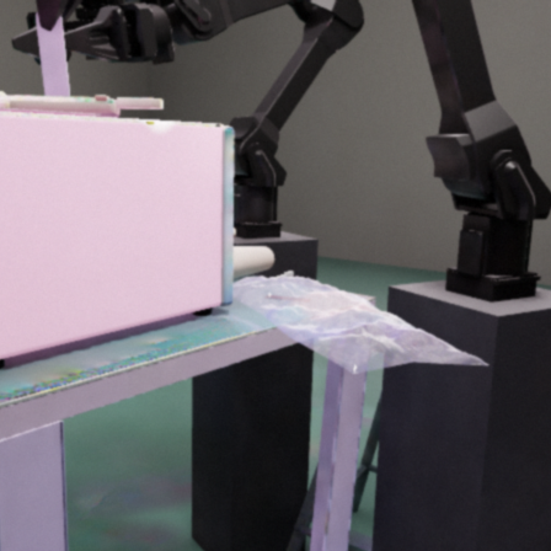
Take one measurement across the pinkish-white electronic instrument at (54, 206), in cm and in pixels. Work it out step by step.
Actual size ≈ 14.2 cm
Edges: (54, 114), (54, 345)
Size in the image = 345 - 114 = 231 px
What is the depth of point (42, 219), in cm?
42.2
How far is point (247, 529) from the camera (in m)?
1.08
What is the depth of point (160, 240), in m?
0.50
